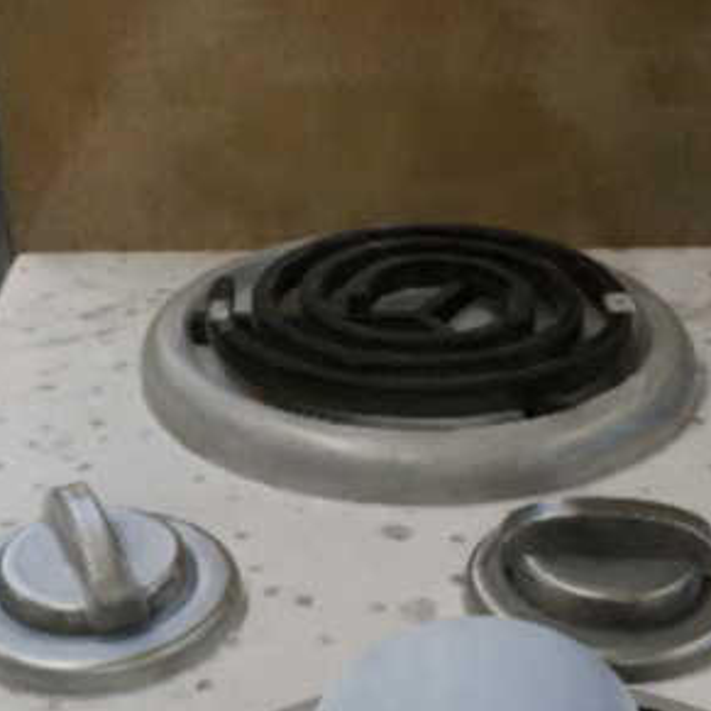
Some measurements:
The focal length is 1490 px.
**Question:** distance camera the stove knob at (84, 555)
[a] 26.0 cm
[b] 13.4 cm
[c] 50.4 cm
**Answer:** a

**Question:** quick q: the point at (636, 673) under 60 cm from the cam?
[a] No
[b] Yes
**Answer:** b

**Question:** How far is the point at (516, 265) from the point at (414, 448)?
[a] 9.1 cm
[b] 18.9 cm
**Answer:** a

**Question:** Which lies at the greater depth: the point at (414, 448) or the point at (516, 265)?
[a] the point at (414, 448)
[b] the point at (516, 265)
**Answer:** b

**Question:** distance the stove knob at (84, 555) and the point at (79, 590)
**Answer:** 0.7 cm

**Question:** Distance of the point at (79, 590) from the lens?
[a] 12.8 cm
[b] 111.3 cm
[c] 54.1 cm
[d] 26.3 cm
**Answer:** d

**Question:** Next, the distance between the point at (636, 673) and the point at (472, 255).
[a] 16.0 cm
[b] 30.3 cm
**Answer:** a

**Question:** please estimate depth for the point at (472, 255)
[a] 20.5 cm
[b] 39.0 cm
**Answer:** b

